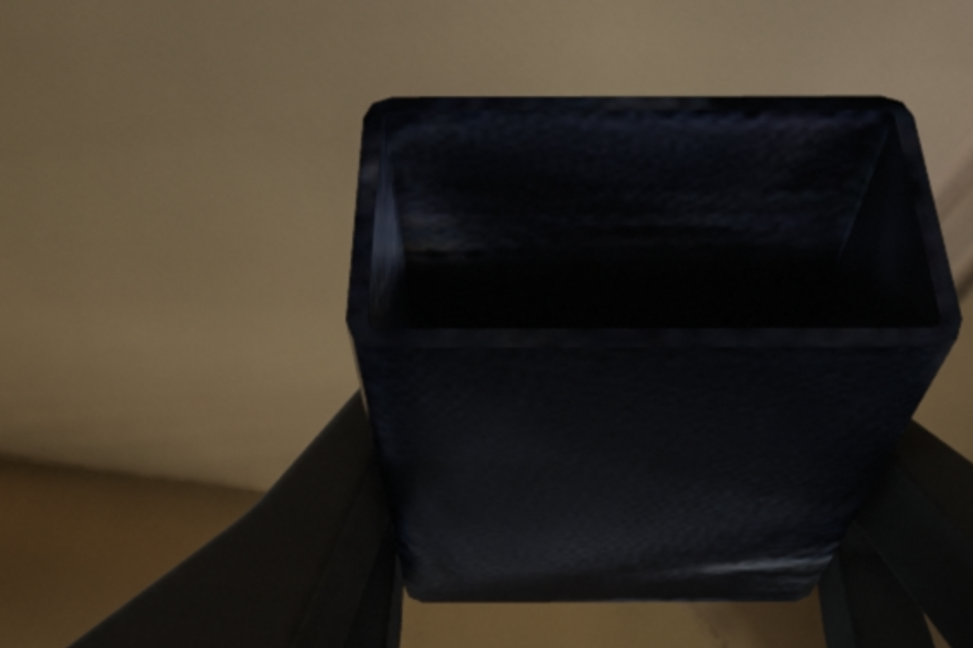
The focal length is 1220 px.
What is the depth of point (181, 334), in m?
0.222
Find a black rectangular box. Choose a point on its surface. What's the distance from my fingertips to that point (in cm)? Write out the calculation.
Where the fingertips would meet: pixel (608, 418), depth ≈ 12.6 cm
Black rectangular box: pixel (762, 336), depth ≈ 8.3 cm
Forward = object depth − fingertip depth = 8.3 − 12.6 = -4.3 cm
Right of the fingertips ≈ 0.7 cm
Down from the fingertips ≈ -0.9 cm
Straight-line distance = √(forward² + right² + down²) = √((-4.3)² + 0.7² + (-0.9)²) = 4.4 cm
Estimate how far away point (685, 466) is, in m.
0.098
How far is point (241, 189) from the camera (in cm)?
18.7
